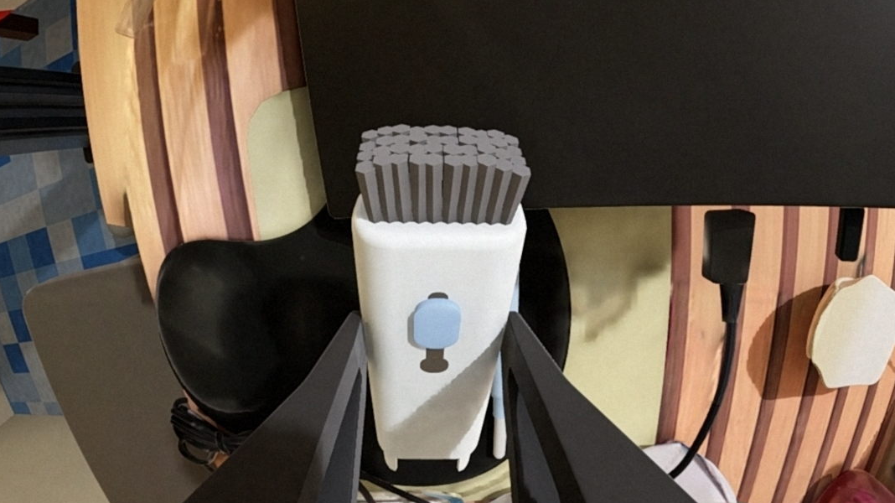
Q: quick check: the black cable near (734, 263) left or right of the tool tip
A: Right
Q: How big is the sideways gap from the hand to the white computer mouse near (840, 351), and which way? (Unit: cm)
A: 22.5 cm to the right
Q: Operator check: the clear slender tube near (133, 9) left or right of TCP?
A: Left
